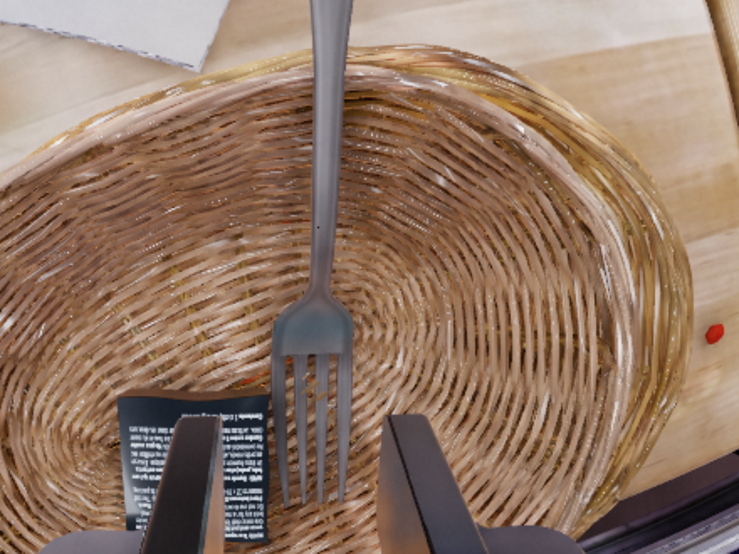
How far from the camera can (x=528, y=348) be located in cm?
18.2

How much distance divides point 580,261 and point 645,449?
5.4 centimetres

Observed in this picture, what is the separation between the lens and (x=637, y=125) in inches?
8.70

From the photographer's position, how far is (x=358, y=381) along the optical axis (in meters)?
0.200

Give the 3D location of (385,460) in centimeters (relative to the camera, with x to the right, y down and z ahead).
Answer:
(0.3, 2.7, 9.1)

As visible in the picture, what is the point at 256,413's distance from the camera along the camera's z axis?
17.7cm

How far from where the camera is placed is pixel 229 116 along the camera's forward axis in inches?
5.76

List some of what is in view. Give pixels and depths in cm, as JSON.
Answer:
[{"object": "wicker basket", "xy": [672, 358], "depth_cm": 15.7}, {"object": "brown basket", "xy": [73, 430], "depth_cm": 18.1}]

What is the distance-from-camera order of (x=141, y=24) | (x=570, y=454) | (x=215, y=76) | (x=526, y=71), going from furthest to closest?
(x=526, y=71) → (x=141, y=24) → (x=570, y=454) → (x=215, y=76)

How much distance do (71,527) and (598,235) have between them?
18.4 centimetres

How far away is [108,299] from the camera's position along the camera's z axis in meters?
0.184

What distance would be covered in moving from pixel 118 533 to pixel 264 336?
12.9cm

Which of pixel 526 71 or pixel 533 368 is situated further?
pixel 526 71

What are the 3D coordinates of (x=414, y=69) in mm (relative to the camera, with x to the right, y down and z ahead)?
(11, -50, 147)

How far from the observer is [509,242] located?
17.8 cm

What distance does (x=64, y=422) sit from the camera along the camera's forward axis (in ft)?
0.593

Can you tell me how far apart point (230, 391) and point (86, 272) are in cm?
5.6
